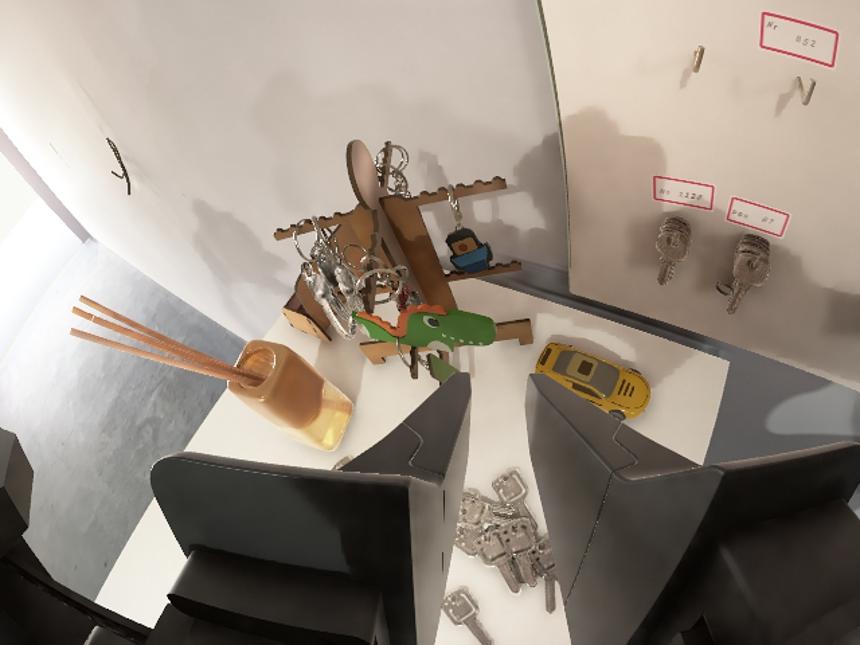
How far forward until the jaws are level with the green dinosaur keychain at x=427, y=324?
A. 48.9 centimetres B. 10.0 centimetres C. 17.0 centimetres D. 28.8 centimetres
B
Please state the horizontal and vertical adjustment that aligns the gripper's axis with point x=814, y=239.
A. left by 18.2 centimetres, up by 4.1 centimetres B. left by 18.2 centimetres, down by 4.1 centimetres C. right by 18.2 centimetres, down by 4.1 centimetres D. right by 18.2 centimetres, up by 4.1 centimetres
D
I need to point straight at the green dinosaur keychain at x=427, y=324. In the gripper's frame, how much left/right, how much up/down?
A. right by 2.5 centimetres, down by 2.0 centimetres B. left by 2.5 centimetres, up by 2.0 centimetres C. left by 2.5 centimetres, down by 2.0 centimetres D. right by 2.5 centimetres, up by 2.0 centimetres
C
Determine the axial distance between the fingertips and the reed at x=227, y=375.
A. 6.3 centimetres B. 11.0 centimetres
B
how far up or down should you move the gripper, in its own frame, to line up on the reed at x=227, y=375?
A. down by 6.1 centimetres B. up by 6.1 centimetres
A
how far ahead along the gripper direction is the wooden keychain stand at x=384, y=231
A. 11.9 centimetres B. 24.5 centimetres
A
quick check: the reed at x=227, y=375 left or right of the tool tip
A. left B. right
A
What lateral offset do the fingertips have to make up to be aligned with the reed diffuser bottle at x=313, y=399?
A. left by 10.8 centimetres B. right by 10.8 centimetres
A
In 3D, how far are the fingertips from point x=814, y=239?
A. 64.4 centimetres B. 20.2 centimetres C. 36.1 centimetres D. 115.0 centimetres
B
